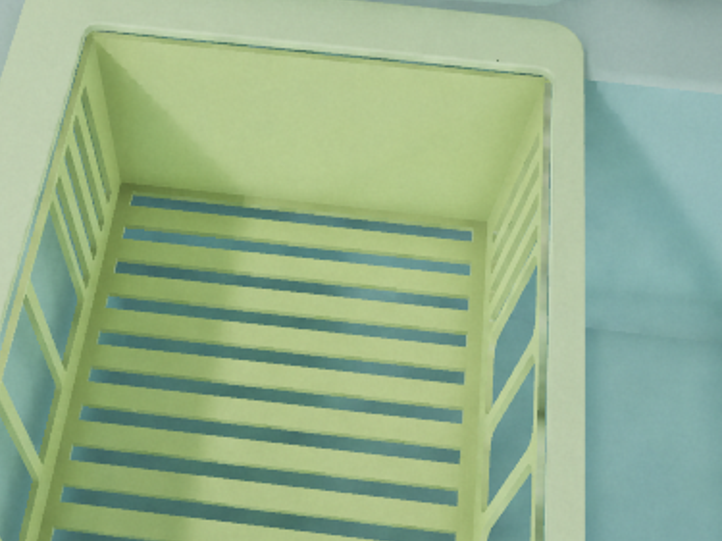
Range to the toy dish rack at x=378, y=149? -> 32.6 centimeters
camera to the spot at x=143, y=166 distance pls -> 33.8 centimeters
Please report the distance between the lens and the spot at x=258, y=282. -> 38.0 centimeters
am i right that the spot at x=557, y=432 is further from camera than the spot at x=468, y=513
Return a boolean. -> false
How big is the depth gap between the spot at x=260, y=91 and the spot at x=27, y=266? -> 4.3 centimeters
How far would I have to move to get from the toy dish rack at x=378, y=149 to the spot at x=468, y=513 in a straight line? -> 8.9 centimeters
